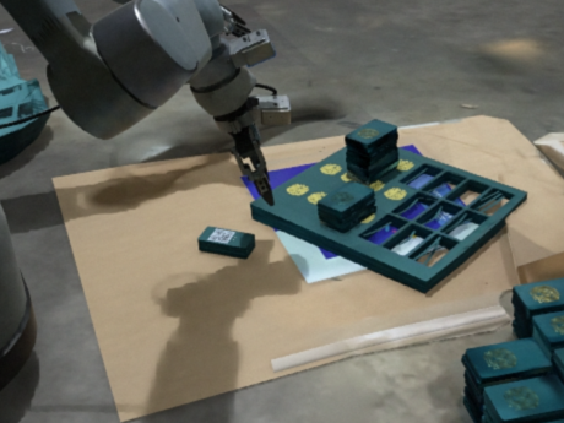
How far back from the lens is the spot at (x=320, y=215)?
Roughly 1.29 m from the viewpoint.
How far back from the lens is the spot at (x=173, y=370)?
Roughly 1.06 m from the viewpoint.
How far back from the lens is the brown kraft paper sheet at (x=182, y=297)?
Roughly 1.19 m from the viewpoint.
